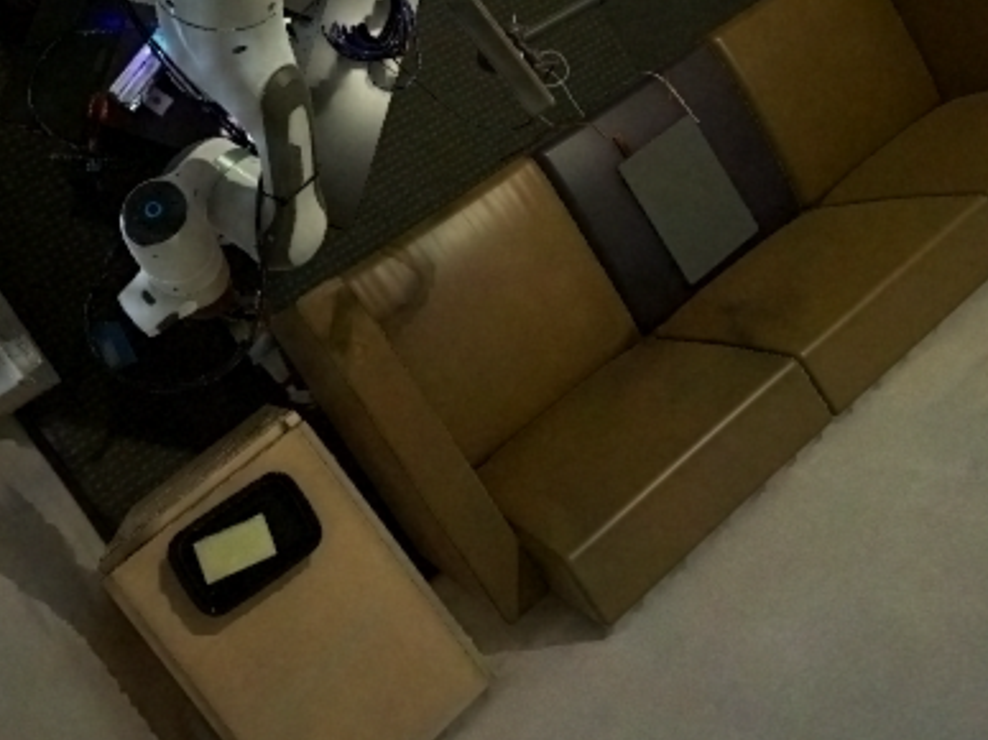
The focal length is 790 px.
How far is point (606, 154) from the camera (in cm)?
184.1
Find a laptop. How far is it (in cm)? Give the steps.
Position in the image: (693, 213)
Edge pixels: (652, 140), (724, 259)
Apparent span = √((724 - 652)² + (259 - 140)²) = 139 px
Real span ≈ 33.7 cm
Distance from the camera = focal length × real span / apparent span = 790 × 33.7 / 139 = 191.5 cm
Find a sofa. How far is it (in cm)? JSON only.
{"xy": [711, 435], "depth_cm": 137.1}
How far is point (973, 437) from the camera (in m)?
1.193
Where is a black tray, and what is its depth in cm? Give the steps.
Position in the image: (276, 501)
Edge pixels: (181, 586), (308, 501)
Apparent span = √((308 - 181)² + (586 - 501)²) = 153 px
Real span ≈ 22.6 cm
Distance from the camera = focal length × real span / apparent span = 790 × 22.6 / 153 = 116.7 cm
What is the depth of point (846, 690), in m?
0.924
